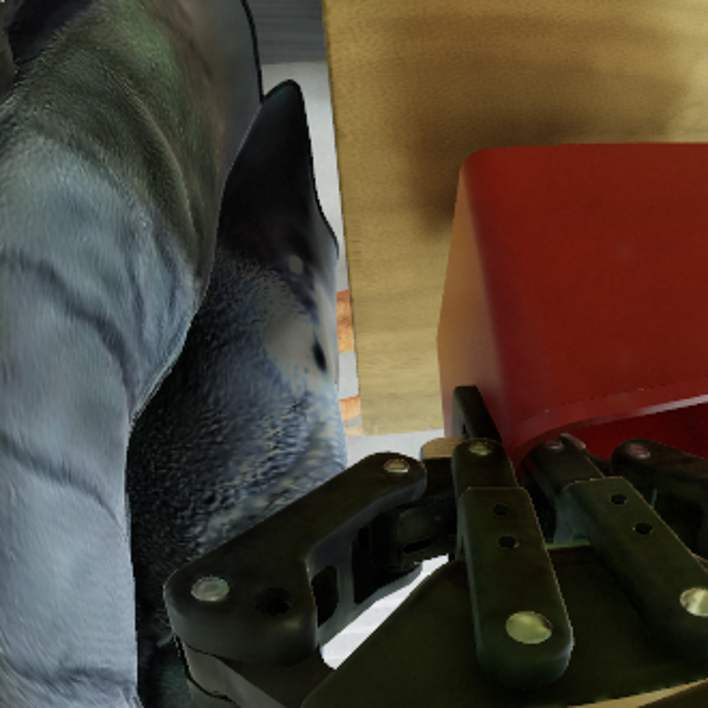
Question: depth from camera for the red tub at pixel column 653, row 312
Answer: 12.5 cm.

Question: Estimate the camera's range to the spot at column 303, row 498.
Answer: 10.6 cm.

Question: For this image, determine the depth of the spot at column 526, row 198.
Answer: 15.1 cm.

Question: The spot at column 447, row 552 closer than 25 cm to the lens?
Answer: Yes.

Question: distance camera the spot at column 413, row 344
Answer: 32.1 cm.

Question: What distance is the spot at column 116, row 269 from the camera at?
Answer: 21.8 cm.

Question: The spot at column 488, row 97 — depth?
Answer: 18.1 cm.

